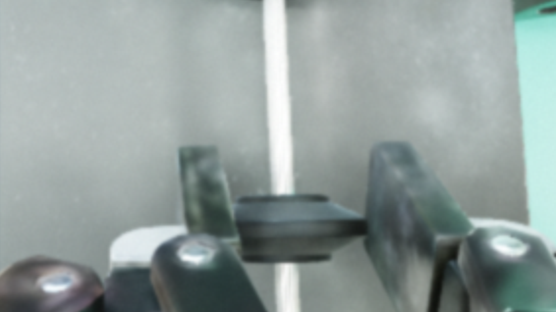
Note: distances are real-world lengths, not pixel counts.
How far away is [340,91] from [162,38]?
0.04 meters

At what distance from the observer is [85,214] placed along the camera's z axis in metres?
0.19

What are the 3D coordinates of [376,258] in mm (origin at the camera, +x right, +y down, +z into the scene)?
(17, 18, 169)

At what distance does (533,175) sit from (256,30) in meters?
0.16

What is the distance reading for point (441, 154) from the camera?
206 millimetres

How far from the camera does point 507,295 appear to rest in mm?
120

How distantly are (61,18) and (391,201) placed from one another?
0.273 feet

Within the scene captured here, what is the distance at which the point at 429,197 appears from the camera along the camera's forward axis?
0.492ft

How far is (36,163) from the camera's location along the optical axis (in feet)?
0.63

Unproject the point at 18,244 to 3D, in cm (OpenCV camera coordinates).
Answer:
(-5.4, 1.8, 19.0)

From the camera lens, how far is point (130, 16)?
198 millimetres

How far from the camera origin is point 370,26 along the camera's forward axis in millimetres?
206

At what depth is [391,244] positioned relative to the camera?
0.16 m
